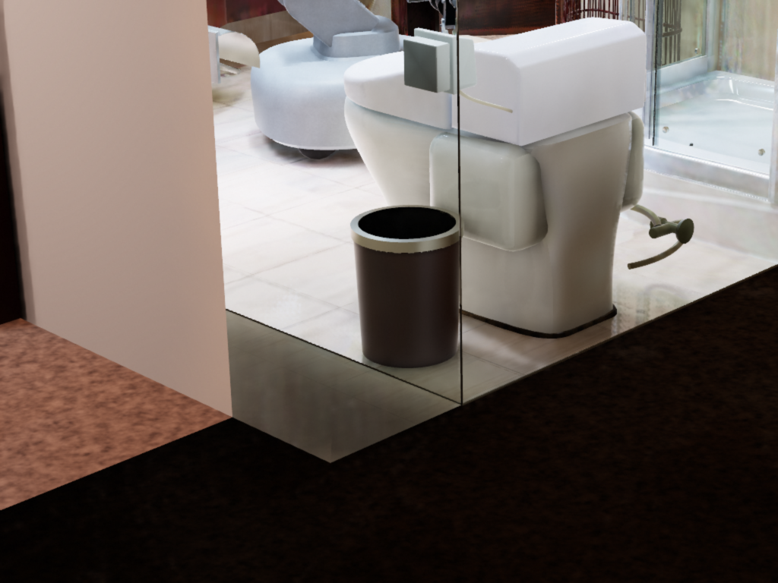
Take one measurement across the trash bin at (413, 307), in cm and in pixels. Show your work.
Physical span ≈ 35.1 cm
Edges: (404, 205), (406, 368)
Span in the image = √((406 - 404)² + (368 - 205)²) = 163 px
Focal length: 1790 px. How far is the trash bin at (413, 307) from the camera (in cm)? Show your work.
Depth = focal length × physical span / span in the image = 1790 × 35.1 / 163 = 385.5 cm
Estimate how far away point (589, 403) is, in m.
3.477
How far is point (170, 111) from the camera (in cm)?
332.5
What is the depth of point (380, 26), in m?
5.045
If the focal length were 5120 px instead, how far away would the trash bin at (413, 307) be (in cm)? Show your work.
Depth = focal length × physical span / span in the image = 5120 × 35.1 / 163 = 1102.5 cm
